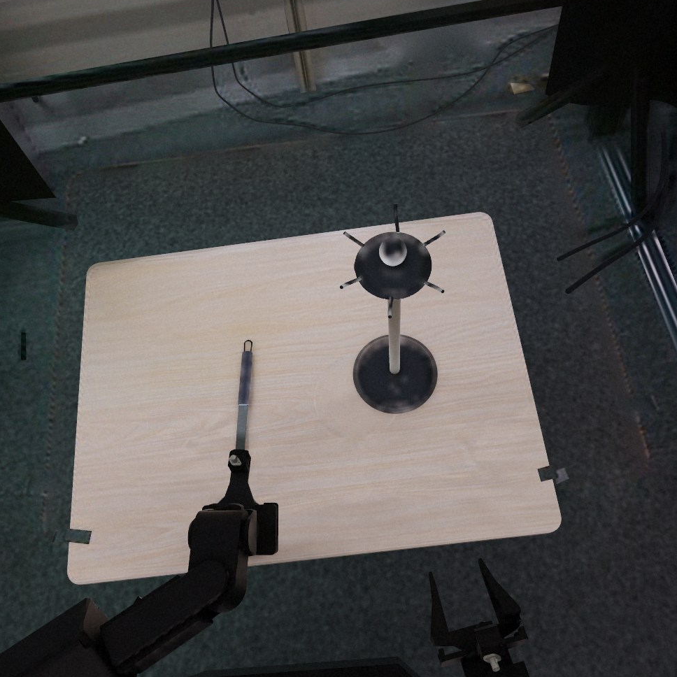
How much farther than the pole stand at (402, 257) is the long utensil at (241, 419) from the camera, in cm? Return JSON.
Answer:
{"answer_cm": 37.5}
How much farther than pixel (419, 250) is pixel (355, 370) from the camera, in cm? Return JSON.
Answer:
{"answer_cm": 36.5}
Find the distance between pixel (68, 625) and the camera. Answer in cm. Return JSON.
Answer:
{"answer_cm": 69.4}
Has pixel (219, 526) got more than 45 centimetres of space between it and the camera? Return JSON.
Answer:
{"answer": true}
